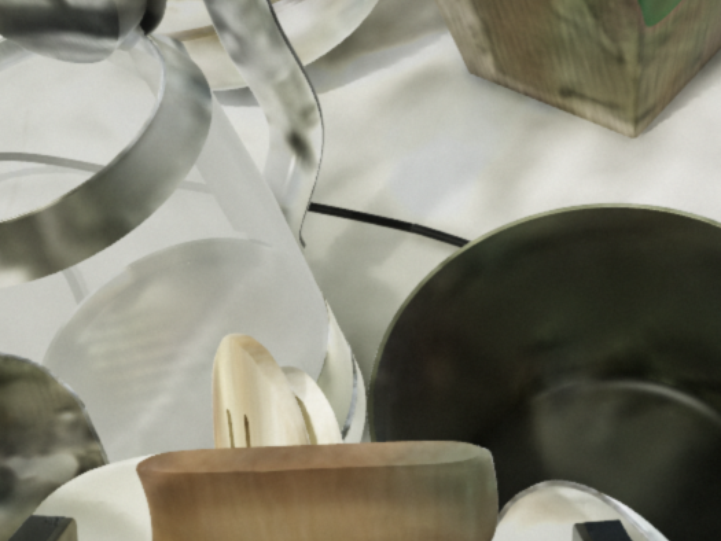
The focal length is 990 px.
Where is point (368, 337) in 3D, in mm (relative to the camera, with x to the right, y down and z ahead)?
(4, 36, 534)

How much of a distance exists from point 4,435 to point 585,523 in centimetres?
18.1

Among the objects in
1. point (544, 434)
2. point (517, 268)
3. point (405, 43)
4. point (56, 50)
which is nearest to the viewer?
point (56, 50)

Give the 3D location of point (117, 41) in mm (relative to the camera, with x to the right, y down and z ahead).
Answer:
(-87, -82, 357)

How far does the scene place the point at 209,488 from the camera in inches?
5.73

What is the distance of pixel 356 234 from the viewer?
58.5 cm

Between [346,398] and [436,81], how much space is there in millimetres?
266

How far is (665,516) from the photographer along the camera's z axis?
0.426m

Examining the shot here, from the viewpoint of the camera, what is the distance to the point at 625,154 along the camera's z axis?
1.879 feet

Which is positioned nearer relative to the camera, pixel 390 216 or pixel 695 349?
pixel 695 349

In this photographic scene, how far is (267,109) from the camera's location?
0.489m

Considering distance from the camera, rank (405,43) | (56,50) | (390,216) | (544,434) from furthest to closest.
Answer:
(405,43) → (390,216) → (544,434) → (56,50)

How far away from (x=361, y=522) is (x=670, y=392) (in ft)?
1.125

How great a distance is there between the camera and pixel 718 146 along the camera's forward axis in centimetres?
55.9

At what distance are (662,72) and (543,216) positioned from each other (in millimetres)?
195

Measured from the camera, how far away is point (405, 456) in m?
0.143

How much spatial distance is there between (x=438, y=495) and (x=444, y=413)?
0.292 metres

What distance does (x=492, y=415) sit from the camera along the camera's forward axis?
469mm

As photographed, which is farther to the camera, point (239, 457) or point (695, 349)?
point (695, 349)

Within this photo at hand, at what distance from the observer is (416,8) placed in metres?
0.712

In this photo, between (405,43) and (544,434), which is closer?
(544,434)

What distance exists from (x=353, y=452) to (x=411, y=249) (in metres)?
0.425

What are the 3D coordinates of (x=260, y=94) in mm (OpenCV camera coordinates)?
(-48, -85, 479)
